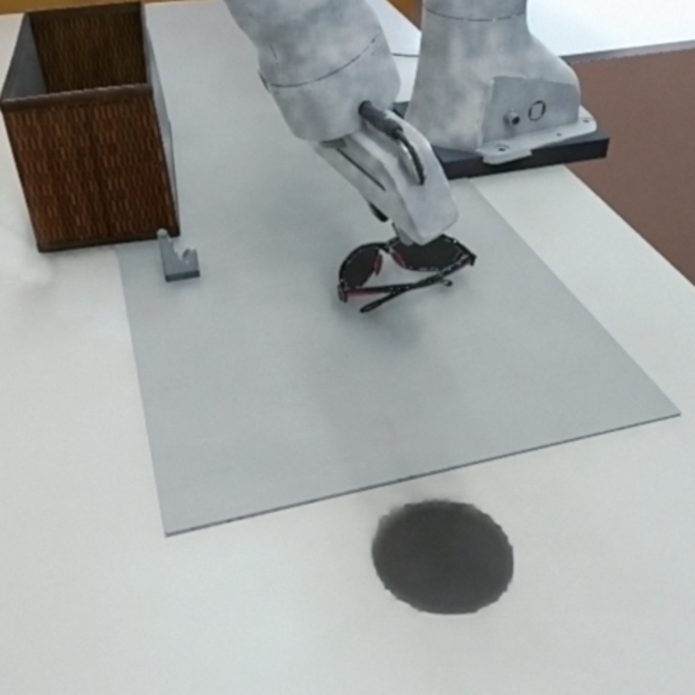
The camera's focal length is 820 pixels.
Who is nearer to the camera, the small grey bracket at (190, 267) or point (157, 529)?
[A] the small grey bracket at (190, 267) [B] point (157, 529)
[B] point (157, 529)

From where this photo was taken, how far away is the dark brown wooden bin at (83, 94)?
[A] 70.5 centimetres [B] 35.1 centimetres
[A] 70.5 centimetres

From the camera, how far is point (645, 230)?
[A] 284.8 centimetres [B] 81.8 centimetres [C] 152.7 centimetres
[C] 152.7 centimetres

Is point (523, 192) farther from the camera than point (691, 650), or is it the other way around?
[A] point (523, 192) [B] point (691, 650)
[A] point (523, 192)

